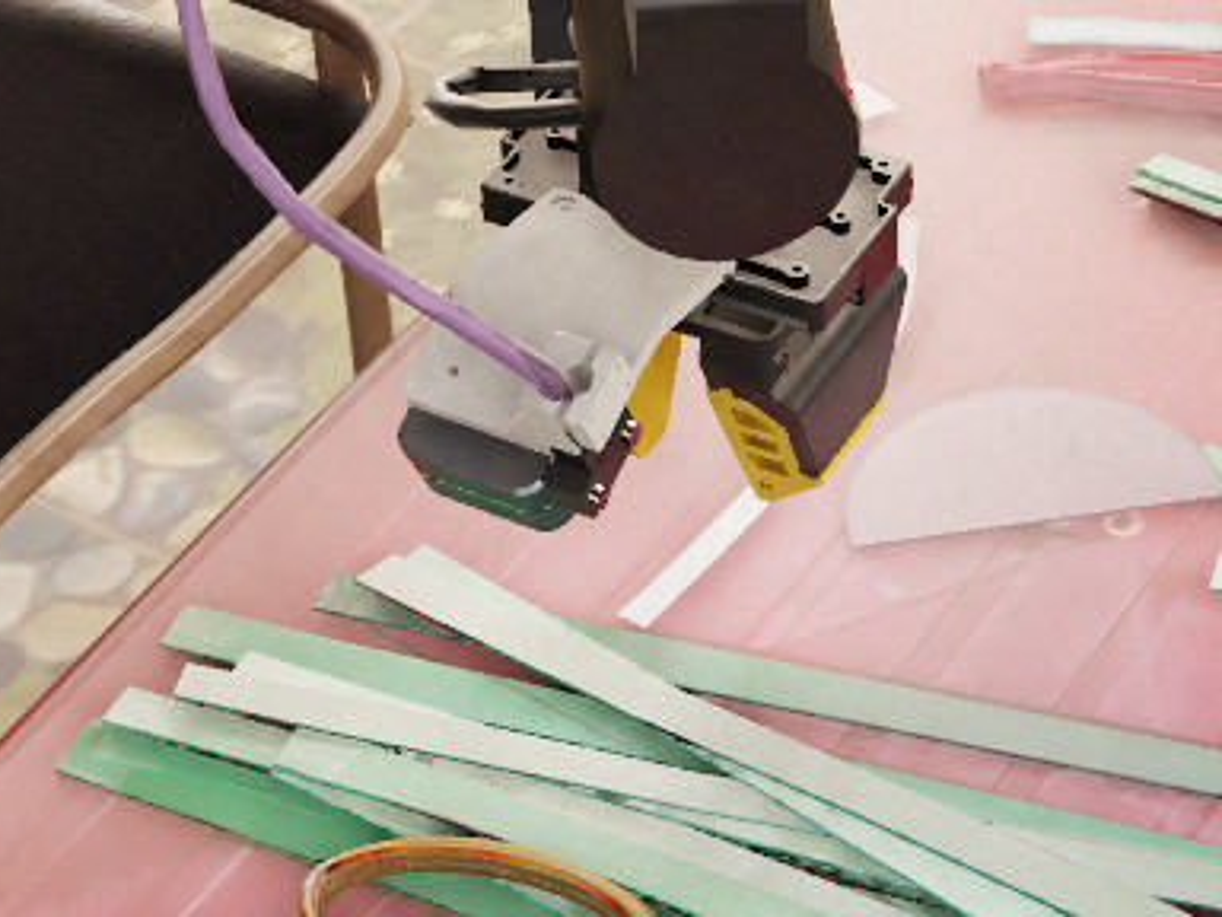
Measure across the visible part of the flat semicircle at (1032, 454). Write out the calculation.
Actual span ≈ 9.1 cm
Edges: (853, 479), (1184, 433)
Span in pixels = √((1184 − 853)² + (479 − 433)²) = 334 px
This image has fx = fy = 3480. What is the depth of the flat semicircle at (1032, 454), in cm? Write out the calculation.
Distance from the camera = focal length × actual span / span in pixels = 3480 × 9.1 / 334 = 94.8 cm
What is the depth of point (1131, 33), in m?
1.083
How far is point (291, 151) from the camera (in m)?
1.403
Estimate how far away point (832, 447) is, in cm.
87.4
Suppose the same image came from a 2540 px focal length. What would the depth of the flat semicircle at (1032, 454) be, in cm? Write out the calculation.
Distance from the camera = focal length × actual span / span in pixels = 2540 × 9.1 / 334 = 69.2 cm
